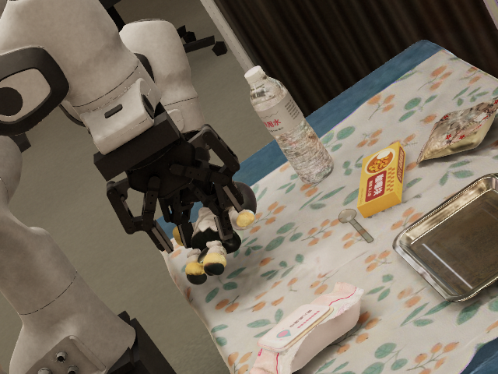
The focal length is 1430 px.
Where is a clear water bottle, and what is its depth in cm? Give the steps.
Location: (303, 148)
Edges: (258, 81), (323, 179)
Size in pixels = √((323 - 258)² + (179 - 81)²) = 118 px
Actual size ≈ 19.5 cm
Distance from the camera = focal length × actual size / size in pixels = 1430 × 19.5 / 118 = 236.3 cm
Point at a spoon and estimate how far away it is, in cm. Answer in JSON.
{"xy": [345, 215], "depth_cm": 216.6}
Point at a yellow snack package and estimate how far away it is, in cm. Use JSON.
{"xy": [386, 187], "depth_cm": 211.9}
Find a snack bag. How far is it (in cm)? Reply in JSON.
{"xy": [443, 138], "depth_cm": 212.7}
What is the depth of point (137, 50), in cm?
208.1
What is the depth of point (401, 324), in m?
1.83
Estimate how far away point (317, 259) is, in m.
2.10
